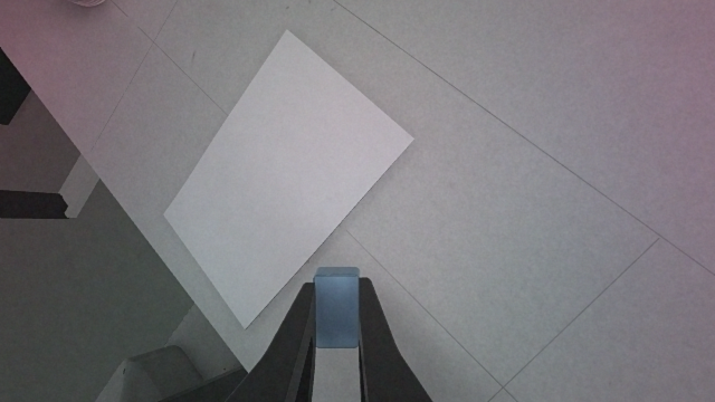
In terms of distance to the camera, between the spot at x=296, y=384 and the white paper sheet at x=244, y=184 the larger belongs to the white paper sheet at x=244, y=184.
The direct distance between the spot at x=291, y=275 and the white paper sheet at x=244, y=184 works out to 6.2 cm.
The spot at x=211, y=357 lies at roughly 87.2 cm from the camera.
In this image, the depth of the spot at x=198, y=342 is roughly 89.0 cm.
